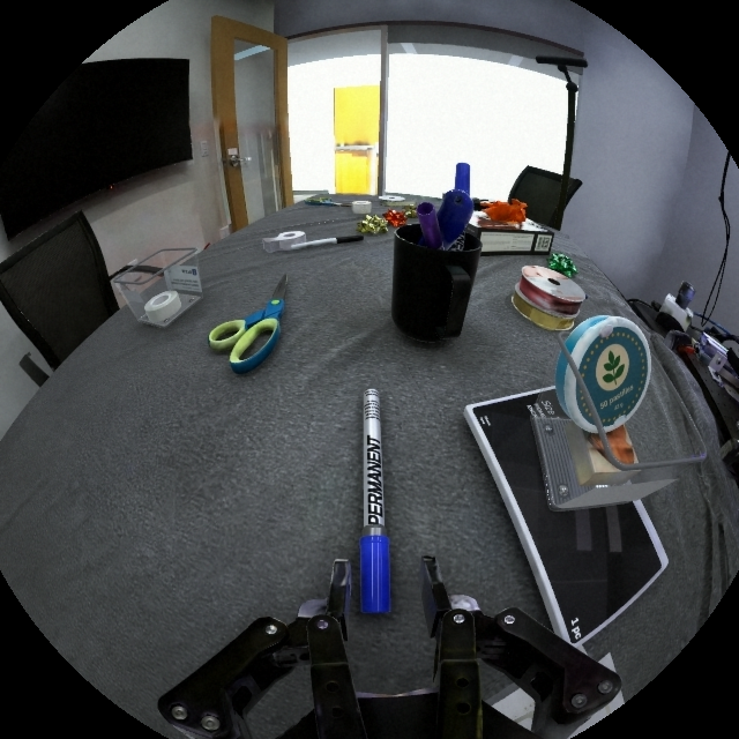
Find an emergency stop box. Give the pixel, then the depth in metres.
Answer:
[670, 310], 0.333 metres

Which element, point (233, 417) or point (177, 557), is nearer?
point (177, 557)

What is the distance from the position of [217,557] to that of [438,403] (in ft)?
0.667

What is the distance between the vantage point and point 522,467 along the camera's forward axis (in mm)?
171

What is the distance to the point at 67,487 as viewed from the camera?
14.5 centimetres

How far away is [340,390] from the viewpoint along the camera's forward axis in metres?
0.245

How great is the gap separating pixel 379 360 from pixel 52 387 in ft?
1.508

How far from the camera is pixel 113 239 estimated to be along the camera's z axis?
104.1 centimetres

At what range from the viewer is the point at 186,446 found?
0.646 ft

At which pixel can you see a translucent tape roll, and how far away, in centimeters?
(280, 245), 47.9 centimeters

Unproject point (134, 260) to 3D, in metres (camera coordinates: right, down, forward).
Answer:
(-1.385, -0.643, 1.227)

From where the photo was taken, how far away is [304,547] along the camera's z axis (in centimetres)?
15.0

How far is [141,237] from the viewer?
1.224 meters

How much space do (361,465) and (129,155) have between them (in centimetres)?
182.2

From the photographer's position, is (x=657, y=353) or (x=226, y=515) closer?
(x=226, y=515)

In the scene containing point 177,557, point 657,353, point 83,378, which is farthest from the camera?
point 657,353

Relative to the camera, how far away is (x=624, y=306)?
0.399 metres

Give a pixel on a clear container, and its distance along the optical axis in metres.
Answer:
(575, 478), 0.119 metres

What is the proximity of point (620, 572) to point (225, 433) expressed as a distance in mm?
309

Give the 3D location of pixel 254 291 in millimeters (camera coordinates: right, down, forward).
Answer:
(-162, -110, 377)

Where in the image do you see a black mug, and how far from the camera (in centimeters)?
(435, 299), 24.6 centimeters
